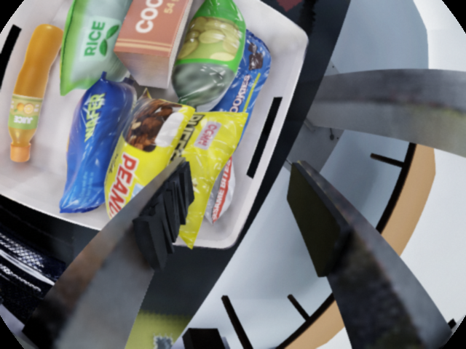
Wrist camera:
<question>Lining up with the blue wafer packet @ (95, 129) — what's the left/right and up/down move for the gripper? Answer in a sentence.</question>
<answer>Shift it 0.100 m to the left and 0.024 m up.</answer>
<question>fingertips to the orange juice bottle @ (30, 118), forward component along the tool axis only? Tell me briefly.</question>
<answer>About 0.047 m, forward only.</answer>
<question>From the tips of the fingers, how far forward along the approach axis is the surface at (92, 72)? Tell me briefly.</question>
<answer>0.015 m along the approach axis.</answer>
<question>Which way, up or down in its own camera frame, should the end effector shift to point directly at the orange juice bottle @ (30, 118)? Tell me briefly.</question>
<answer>Up, as the camera sees it.</answer>
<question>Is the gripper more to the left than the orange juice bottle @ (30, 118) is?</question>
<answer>No.</answer>
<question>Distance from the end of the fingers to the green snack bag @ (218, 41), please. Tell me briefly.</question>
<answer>Around 0.119 m, I'd say.</answer>
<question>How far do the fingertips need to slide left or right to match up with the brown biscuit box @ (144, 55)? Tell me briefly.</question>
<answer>From here, 0.056 m to the left.</answer>
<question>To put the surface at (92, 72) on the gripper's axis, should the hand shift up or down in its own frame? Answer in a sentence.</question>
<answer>In the end effector's frame, pointing straight at the surface at (92, 72) requires the gripper to move up.</answer>
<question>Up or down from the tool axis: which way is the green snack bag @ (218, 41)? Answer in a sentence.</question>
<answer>In the gripper's own frame, pointing straight at the green snack bag @ (218, 41) requires the gripper to move up.</answer>
